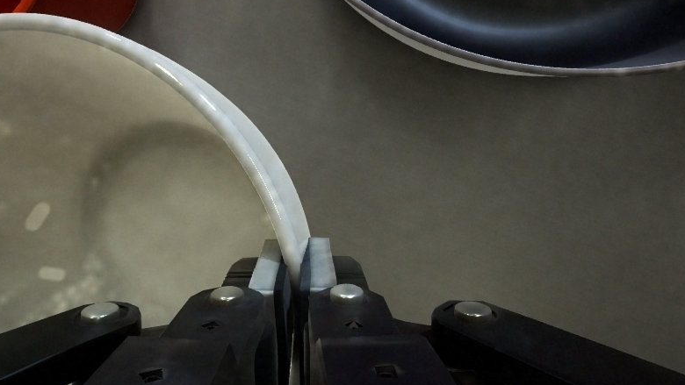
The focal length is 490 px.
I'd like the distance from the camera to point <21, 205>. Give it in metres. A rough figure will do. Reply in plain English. Point <21, 205> sits 0.16m from the camera.
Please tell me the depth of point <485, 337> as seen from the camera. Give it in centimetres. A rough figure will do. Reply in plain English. From where the picture was taken, point <485, 337> is about 7cm away.
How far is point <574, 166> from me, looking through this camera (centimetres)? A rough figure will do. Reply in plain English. Point <574, 166> appears at a camera distance of 25cm.
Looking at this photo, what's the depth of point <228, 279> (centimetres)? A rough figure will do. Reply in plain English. The distance from the camera to point <228, 279> is 10cm.
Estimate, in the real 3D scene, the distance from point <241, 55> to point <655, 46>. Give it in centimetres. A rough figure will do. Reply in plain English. The straight-line distance between point <241, 55> and point <655, 46> is 19cm.
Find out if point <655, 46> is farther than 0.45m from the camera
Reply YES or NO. NO
